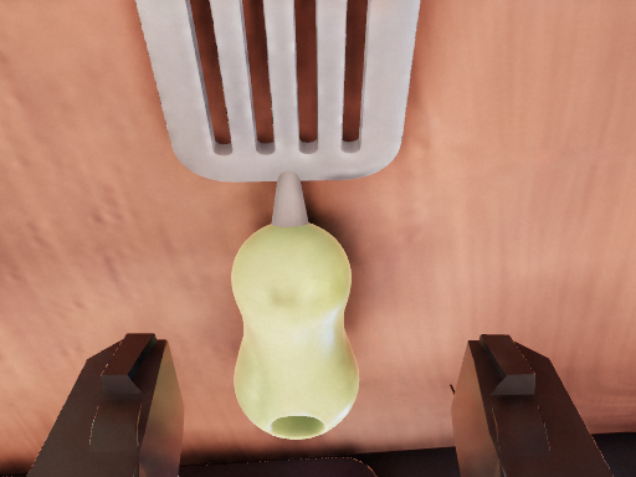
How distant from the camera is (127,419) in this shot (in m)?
0.10

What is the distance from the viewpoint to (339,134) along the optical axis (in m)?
0.10

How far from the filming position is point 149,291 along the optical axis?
0.423 ft

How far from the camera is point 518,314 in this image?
136 mm

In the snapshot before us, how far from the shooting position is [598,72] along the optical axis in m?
0.10

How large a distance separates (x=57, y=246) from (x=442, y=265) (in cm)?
6.7

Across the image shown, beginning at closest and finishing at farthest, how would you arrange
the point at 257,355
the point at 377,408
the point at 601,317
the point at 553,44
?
the point at 553,44 → the point at 257,355 → the point at 601,317 → the point at 377,408

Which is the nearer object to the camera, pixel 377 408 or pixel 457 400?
pixel 457 400

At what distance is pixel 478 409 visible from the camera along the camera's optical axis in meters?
0.10

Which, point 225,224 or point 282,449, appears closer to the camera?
point 225,224

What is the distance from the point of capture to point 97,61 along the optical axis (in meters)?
0.10

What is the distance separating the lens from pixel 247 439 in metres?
0.17

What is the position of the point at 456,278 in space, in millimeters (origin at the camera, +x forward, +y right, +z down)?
(128, 25, 7)

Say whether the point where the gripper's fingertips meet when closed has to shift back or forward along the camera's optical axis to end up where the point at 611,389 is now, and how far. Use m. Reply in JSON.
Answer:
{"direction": "forward", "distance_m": 0.039}

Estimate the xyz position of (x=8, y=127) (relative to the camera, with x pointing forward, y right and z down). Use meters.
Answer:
(0.103, -0.045, -0.016)

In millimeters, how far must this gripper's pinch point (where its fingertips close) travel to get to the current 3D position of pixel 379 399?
44

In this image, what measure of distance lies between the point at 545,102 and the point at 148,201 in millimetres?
62

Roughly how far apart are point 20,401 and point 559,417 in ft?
0.37

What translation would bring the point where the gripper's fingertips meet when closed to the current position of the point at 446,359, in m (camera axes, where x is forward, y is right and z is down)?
(0.030, 0.027, 0.002)

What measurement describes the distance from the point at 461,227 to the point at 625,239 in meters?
0.03

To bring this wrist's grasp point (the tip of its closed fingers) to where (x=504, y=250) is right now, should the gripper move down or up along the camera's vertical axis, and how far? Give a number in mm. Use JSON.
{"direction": "up", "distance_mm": 21}

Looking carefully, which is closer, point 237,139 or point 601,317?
point 237,139

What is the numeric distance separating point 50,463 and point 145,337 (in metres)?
0.02

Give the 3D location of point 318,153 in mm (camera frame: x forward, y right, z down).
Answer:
(102, 0, -12)

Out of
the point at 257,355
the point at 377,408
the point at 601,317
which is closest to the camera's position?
the point at 257,355

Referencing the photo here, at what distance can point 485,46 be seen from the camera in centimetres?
9.5
